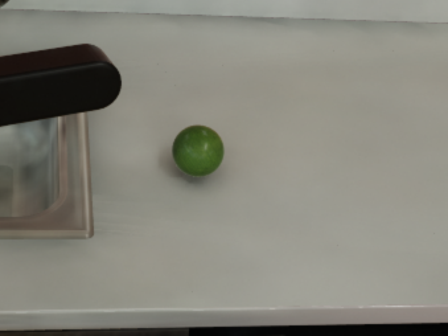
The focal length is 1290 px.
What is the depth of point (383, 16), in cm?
186.4
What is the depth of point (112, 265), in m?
1.334
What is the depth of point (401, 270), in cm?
138.6
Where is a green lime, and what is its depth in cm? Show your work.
Position in the image: (205, 147)
Edge pixels: (172, 150), (224, 150)
Size in pixels = 224 − 172 = 52 px
True size ≈ 6.0 cm
Depth = focal length × true size / size in pixels = 1290 × 6.0 / 52 = 148.8 cm
